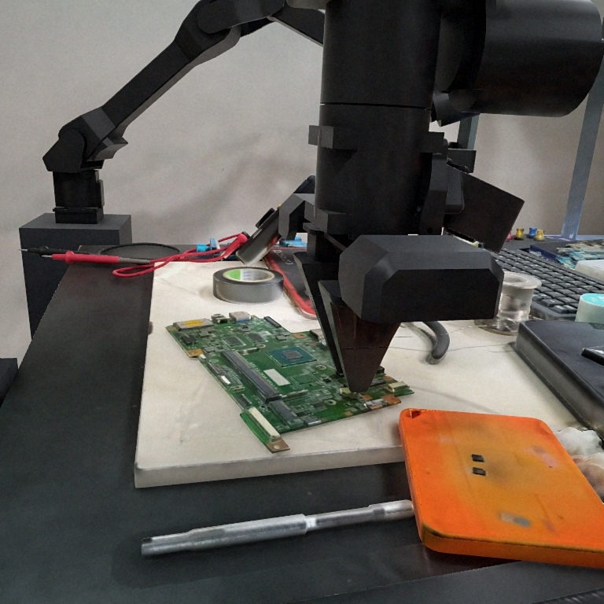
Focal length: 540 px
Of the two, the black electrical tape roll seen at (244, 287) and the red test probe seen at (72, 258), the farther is the red test probe.
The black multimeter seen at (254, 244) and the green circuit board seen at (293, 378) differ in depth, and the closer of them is the green circuit board.
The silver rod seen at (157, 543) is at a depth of 216 millimeters.
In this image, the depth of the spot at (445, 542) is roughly 213 millimeters.
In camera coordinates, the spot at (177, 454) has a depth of 269 millimeters.
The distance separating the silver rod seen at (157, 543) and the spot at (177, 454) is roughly 57 millimeters.
